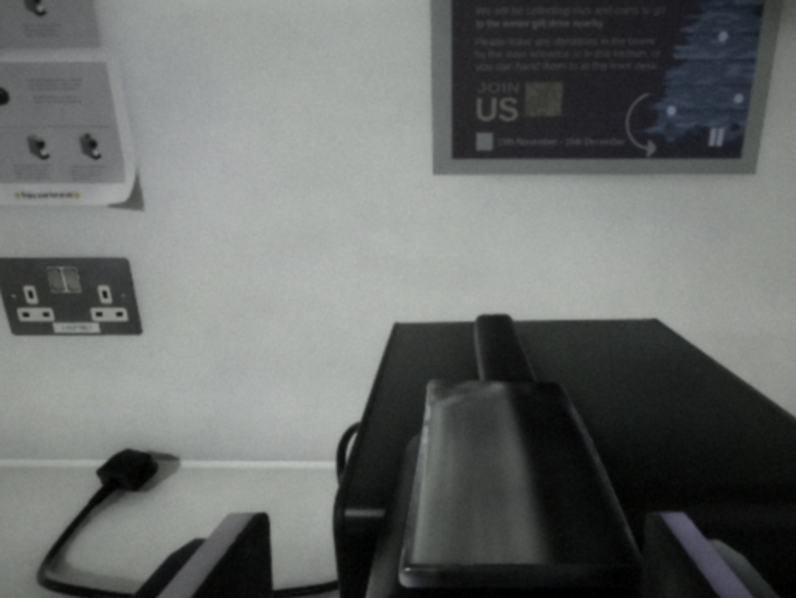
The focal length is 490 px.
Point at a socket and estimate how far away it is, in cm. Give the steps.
Location: (31, 306)
Edges: (1, 296), (134, 296)
Apparent size = 134 - 1 = 133 px
Physical size: about 14.4 cm
Distance = focal length * physical size / apparent size = 490 * 14.4 / 133 = 53.1 cm
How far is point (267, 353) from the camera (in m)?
0.537
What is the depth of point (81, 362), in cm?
54.3
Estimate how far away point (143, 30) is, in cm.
45.1
